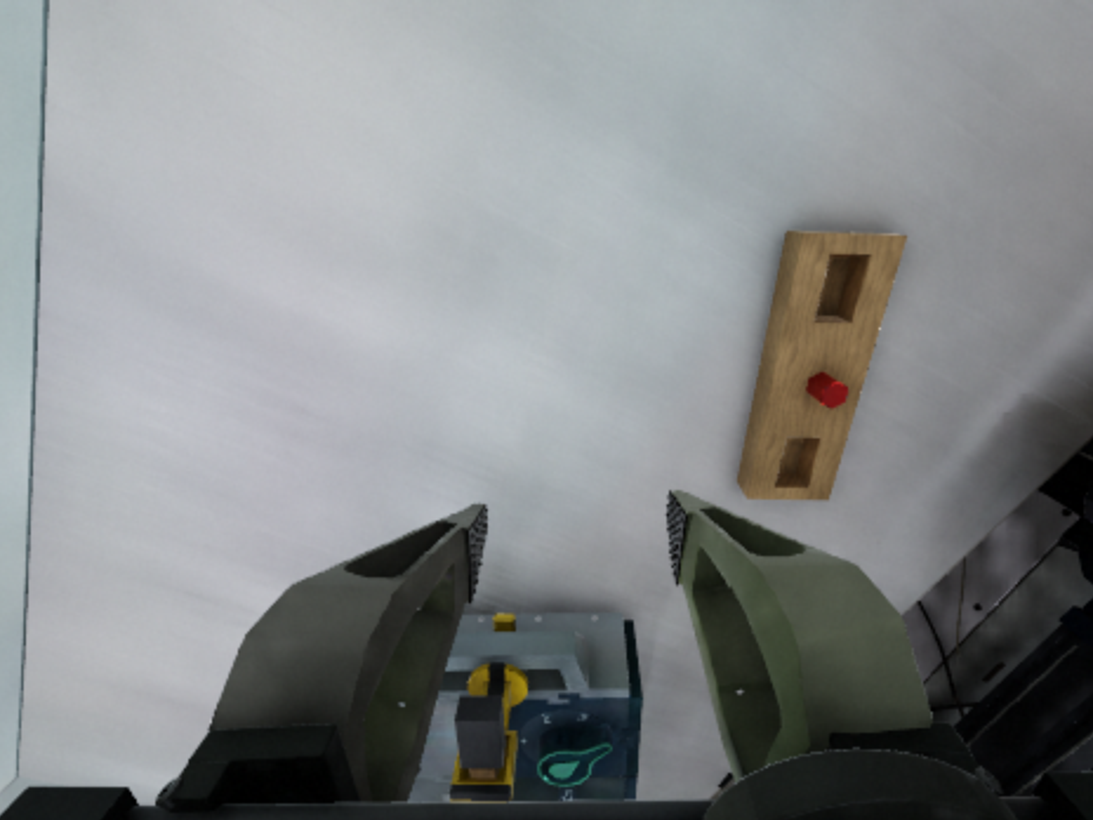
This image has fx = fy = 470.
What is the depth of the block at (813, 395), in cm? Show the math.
Actual size ≈ 18.8 cm
Opposite edges: (793, 499), (847, 231)
Apparent size = √((847 − 793)² + (499 − 231)²) = 273 px
Depth = focal length × actual size ÷ apparent size = 470 × 18.8 ÷ 273 = 32.4 cm
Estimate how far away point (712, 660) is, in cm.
11.2
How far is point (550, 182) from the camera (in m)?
0.29
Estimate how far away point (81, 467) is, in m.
0.37
